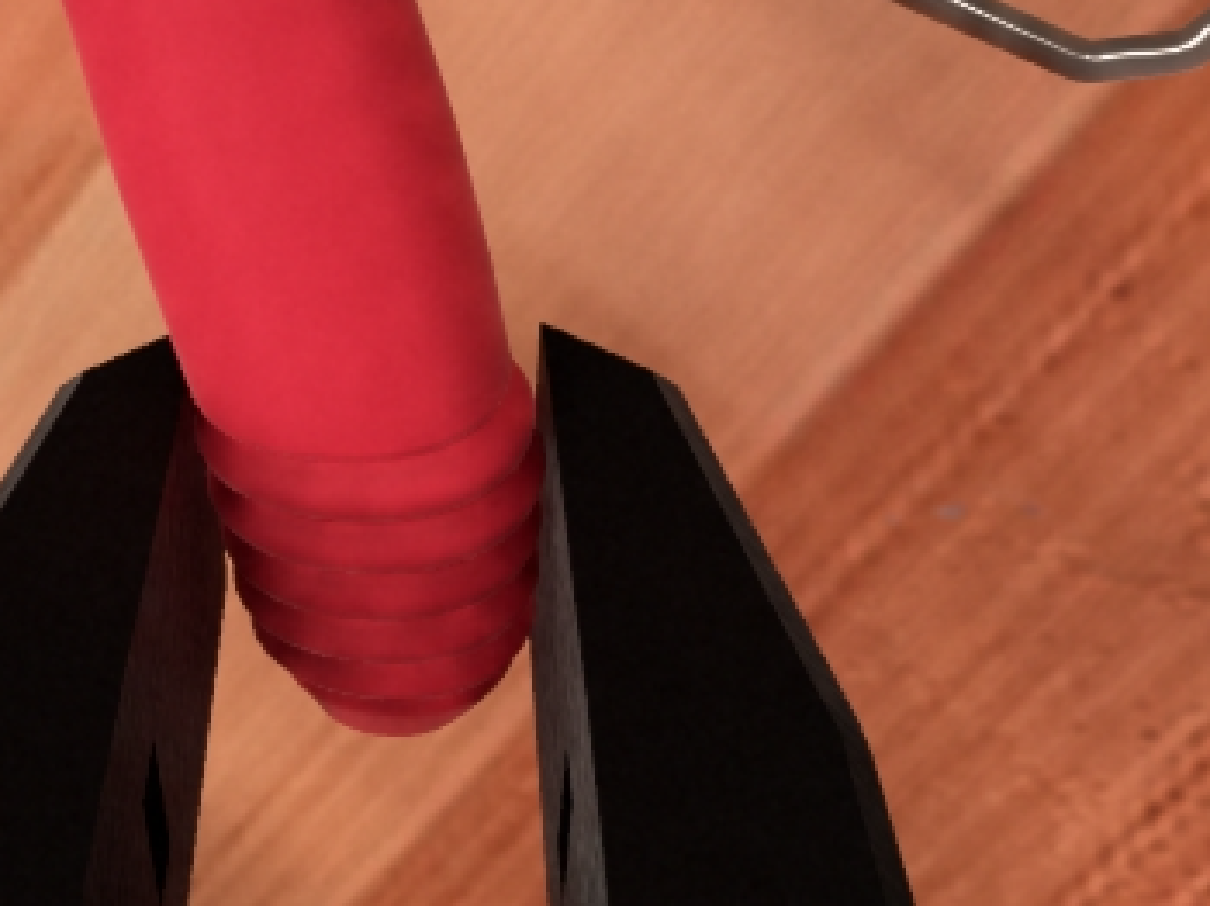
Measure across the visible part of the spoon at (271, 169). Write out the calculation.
Real size ≈ 1.9 cm
Endpoints: (128, 216), (452, 110)
Apparent size = sqrt((452 - 128)^2 + (216 - 110)^2) = 341 px
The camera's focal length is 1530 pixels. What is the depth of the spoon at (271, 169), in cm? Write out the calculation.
Depth = focal length * real size / apparent size = 1530 * 1.9 / 341 = 8.5 cm
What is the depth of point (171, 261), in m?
0.09
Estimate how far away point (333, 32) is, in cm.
7.5
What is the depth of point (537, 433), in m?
0.10
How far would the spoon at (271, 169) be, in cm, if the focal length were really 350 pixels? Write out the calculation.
Depth = focal length * real size / apparent size = 350 * 1.9 / 341 = 2.0 cm
